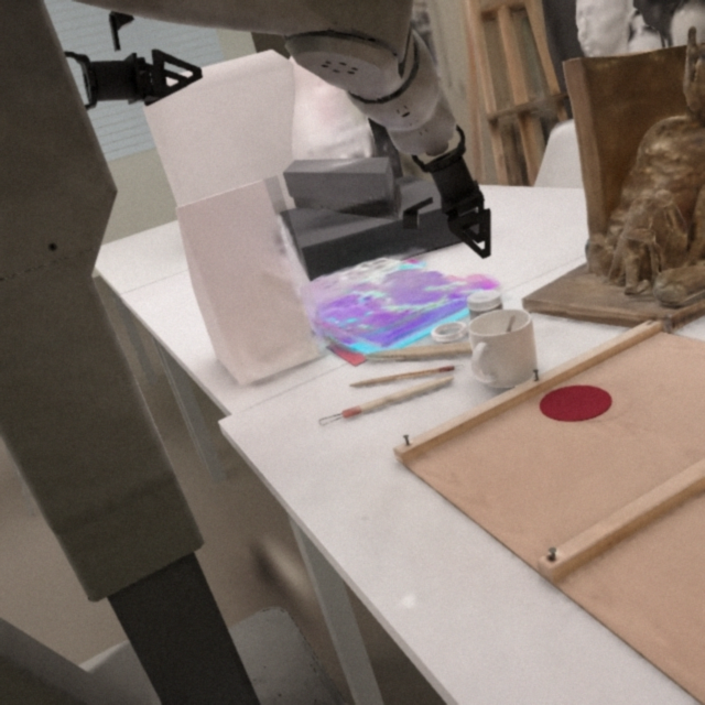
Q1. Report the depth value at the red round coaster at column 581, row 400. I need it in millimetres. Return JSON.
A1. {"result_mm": 867}

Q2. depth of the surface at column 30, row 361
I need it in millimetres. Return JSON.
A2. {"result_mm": 730}

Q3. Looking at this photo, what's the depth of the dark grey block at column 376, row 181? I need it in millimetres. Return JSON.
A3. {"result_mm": 1639}

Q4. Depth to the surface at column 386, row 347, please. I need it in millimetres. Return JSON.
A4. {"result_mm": 1196}

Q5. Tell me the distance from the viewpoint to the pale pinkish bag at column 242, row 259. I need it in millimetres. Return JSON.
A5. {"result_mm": 1156}

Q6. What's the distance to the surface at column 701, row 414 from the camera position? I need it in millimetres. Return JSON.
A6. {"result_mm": 777}

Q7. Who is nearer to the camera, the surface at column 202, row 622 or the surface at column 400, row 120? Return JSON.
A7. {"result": "surface at column 400, row 120"}

